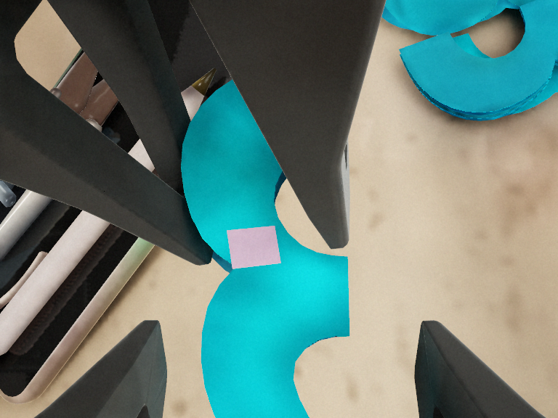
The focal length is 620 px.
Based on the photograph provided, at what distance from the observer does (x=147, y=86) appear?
0.12 metres

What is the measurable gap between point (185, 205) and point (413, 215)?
0.11m

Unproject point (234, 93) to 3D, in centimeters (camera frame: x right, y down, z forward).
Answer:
(-0.9, -2.3, 12.1)

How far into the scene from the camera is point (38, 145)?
80 mm

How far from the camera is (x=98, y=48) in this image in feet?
0.37

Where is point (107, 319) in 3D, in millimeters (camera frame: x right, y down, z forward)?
(-65, 42, 232)

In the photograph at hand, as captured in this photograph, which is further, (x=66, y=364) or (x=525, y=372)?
(x=66, y=364)

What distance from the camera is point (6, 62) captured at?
0.254 ft

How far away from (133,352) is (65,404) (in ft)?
0.06

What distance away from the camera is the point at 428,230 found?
0.664 ft

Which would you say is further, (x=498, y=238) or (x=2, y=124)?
(x=498, y=238)

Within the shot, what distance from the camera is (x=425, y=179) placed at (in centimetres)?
20.7

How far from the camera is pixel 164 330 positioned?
0.734 ft

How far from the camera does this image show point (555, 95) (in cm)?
20.0

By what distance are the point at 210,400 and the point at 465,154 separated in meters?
0.13

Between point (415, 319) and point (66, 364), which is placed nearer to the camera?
point (415, 319)

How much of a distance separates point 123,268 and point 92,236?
0.052ft
